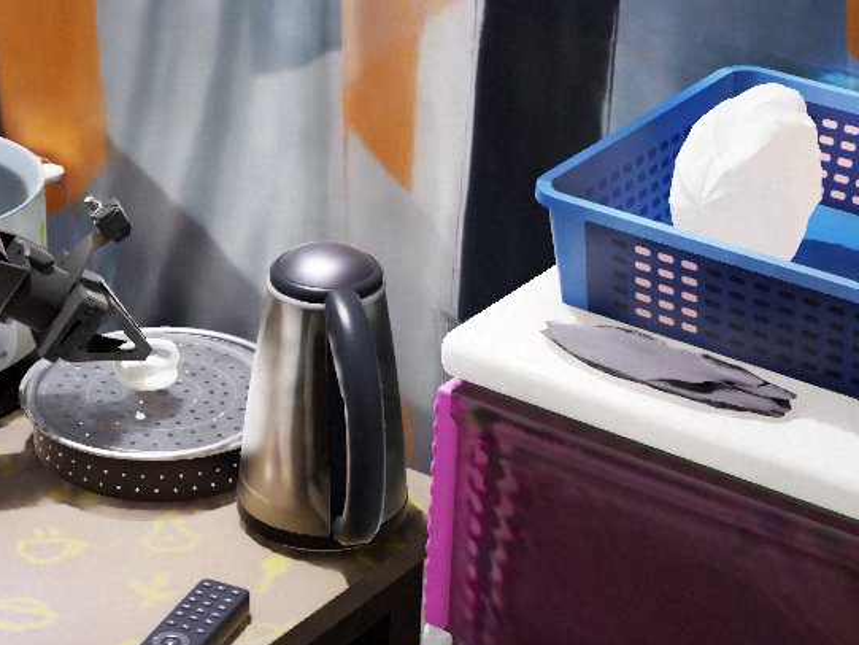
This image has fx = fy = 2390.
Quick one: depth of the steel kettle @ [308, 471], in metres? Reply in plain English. Looks like 1.95m.
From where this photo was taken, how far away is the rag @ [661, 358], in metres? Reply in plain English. Close to 1.49m.
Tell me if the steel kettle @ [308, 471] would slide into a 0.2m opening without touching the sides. yes
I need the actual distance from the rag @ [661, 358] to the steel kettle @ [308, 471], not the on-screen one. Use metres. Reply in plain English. Around 0.52m.
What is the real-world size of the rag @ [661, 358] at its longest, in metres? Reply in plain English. 0.17m, roughly.
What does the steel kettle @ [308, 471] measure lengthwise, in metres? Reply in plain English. I'd guess 0.24m.
